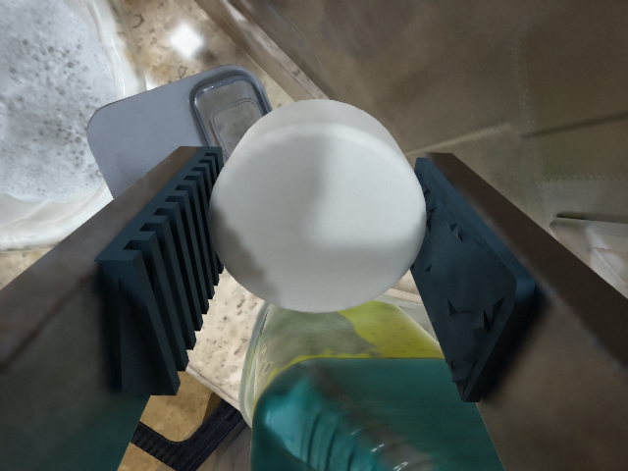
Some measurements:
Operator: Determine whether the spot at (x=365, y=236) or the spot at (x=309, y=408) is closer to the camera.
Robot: spot at (x=365, y=236)
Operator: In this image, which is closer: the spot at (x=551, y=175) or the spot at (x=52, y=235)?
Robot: spot at (x=551, y=175)
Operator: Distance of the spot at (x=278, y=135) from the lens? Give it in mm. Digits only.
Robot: 51
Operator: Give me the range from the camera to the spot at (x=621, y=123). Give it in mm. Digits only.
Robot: 130
